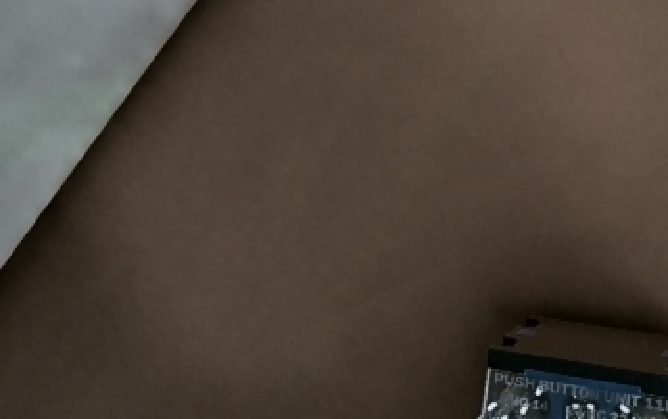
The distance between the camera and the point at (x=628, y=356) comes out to 0.16 meters.
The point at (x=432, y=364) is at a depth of 0.20 meters.
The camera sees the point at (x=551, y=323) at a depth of 0.18 meters.
